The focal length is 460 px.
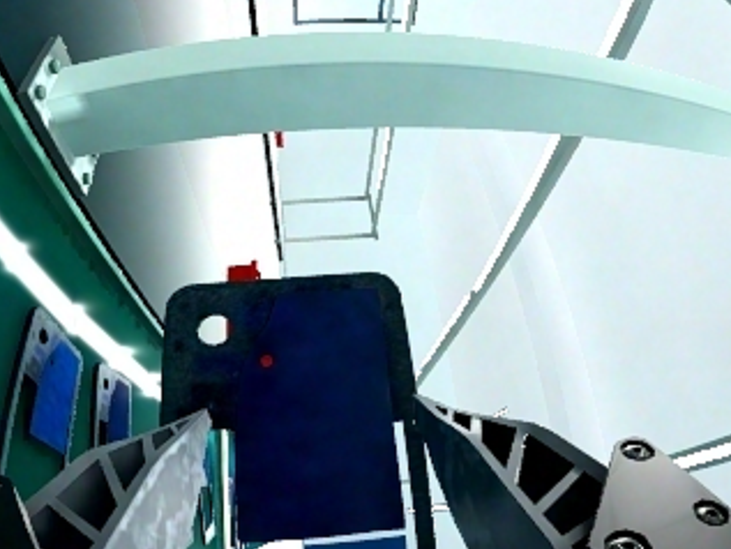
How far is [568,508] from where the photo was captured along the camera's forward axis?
6.4 centimetres

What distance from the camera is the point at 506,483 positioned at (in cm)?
6.4

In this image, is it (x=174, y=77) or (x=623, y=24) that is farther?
(x=623, y=24)

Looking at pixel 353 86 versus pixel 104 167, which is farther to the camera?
pixel 104 167

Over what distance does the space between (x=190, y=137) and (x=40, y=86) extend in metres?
0.105

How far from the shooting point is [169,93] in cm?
24.1

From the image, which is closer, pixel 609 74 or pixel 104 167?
pixel 609 74

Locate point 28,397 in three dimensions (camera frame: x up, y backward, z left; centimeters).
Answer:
(-7.4, -22.0, 20.5)

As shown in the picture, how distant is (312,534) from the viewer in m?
0.108

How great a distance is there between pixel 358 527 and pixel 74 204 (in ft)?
0.982

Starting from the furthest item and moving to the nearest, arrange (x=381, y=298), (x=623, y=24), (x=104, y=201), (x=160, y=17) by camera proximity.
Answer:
(x=623, y=24) > (x=160, y=17) > (x=104, y=201) > (x=381, y=298)

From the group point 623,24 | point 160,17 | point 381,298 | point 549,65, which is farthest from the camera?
point 623,24

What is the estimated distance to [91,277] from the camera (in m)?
0.332

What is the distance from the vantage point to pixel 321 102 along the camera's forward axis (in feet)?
0.887

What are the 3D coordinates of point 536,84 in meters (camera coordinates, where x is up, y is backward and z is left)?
(0.126, -0.273, -0.114)

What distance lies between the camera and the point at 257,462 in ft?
0.380

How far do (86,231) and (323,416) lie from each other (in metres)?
0.280

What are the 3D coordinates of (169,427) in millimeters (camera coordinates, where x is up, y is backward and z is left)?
(-35, -93, 44)

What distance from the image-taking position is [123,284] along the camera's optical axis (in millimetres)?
378

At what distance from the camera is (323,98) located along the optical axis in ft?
0.877

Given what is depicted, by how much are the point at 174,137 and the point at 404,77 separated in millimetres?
151

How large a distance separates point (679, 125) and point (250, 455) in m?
0.394

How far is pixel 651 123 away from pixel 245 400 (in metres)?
0.359
